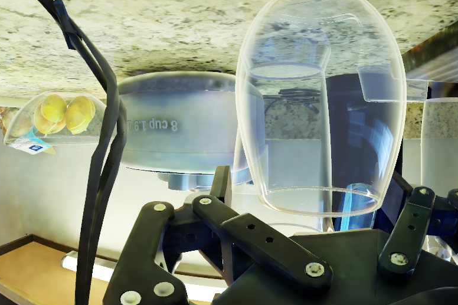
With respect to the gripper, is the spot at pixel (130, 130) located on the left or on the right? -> Left
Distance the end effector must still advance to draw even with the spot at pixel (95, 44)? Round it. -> 6 cm
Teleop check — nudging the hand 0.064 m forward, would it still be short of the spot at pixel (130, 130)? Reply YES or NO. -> YES
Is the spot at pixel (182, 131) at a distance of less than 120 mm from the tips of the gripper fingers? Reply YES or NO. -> NO
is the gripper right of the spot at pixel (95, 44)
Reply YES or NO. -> YES
